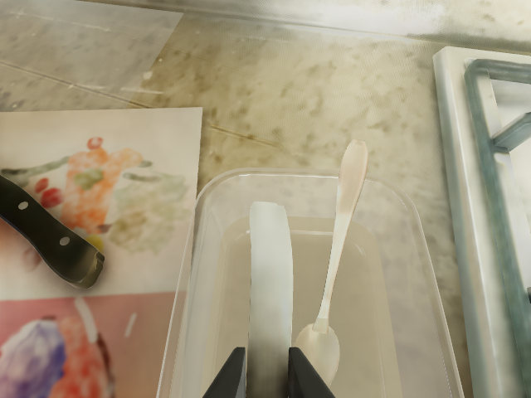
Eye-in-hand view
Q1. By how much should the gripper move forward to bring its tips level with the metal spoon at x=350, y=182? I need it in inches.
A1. 3.0 in

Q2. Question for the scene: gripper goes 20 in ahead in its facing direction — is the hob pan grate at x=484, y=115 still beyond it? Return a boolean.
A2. false

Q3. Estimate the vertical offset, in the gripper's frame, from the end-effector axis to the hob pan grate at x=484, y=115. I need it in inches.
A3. 2.5 in up

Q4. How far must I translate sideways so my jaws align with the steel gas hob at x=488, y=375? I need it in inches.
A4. 4.2 in to the right

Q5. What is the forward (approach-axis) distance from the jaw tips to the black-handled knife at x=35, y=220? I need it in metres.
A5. 0.102 m

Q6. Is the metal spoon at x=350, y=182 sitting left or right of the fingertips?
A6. right

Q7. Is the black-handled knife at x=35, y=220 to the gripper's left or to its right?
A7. left

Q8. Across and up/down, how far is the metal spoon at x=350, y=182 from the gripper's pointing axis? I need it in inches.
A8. 1.7 in to the right and 1.5 in up

